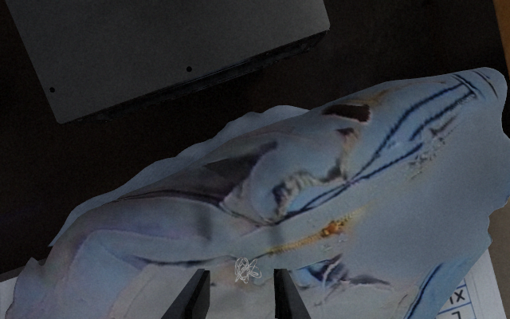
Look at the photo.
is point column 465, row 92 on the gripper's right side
Yes

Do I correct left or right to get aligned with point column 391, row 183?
right

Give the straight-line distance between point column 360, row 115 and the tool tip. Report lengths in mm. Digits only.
121

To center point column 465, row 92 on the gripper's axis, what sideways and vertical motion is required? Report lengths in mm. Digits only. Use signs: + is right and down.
136, -111

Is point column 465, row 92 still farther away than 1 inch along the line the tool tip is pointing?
No

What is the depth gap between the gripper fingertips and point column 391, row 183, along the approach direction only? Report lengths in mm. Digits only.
8

